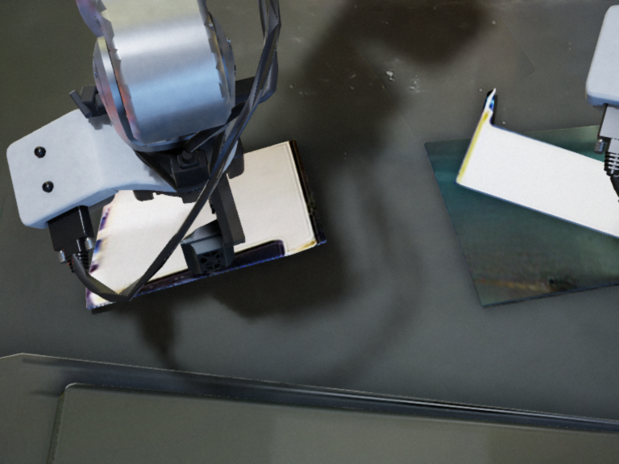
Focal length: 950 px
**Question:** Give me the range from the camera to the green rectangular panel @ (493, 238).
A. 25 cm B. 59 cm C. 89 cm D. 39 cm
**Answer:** B

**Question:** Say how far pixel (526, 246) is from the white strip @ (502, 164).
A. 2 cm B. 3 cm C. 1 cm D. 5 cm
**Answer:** D

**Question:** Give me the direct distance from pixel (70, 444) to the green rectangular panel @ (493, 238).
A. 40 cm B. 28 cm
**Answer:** B

